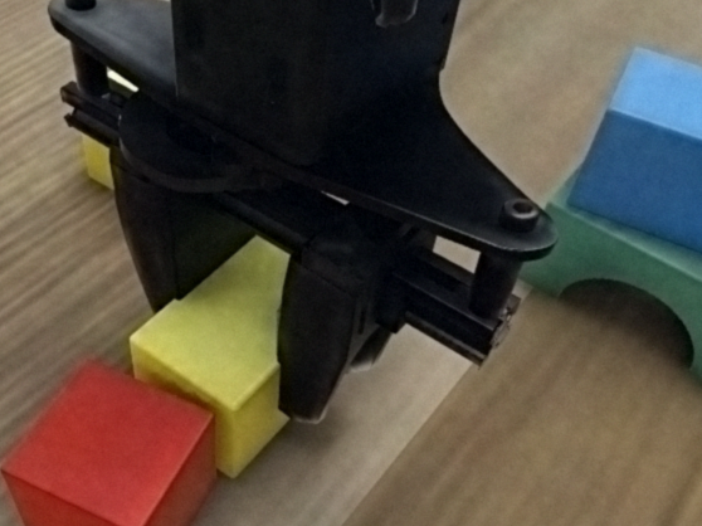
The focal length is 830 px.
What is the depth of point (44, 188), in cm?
23.3
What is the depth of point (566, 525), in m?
0.18
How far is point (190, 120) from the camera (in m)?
0.14
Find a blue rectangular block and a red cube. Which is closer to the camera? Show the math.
Blue rectangular block: at (656, 136), depth: about 17.8 cm
Red cube: at (101, 491), depth: about 14.7 cm
Depths: 14.7 < 17.8
Closer: red cube
